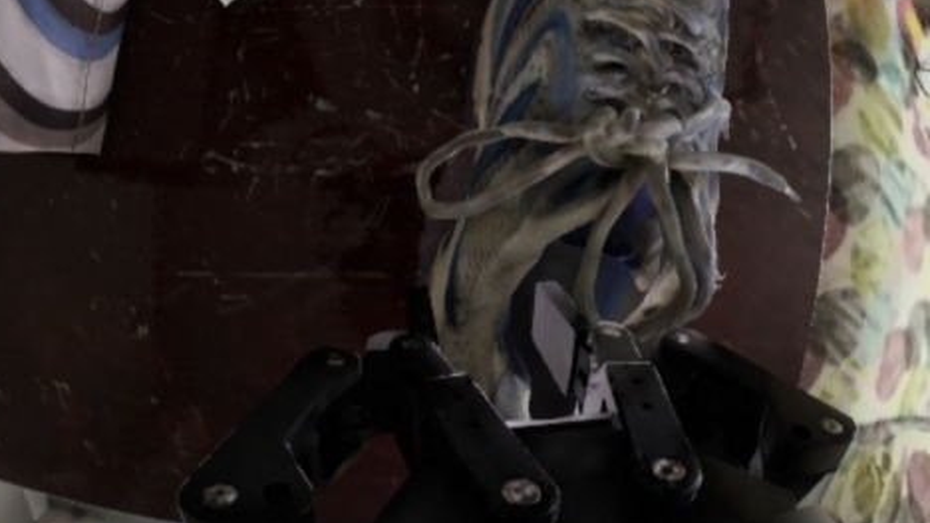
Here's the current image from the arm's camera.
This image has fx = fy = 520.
* **pixel (134,52) lateral side vs the fingertips:** Left.
* **fingertip centering move for pixel (732,339):** 16.3cm right and 5.5cm down.
* **tool tip to pixel (134,52) along axis:** 9.0cm.
* **pixel (732,339) camera range:** 25.8cm.
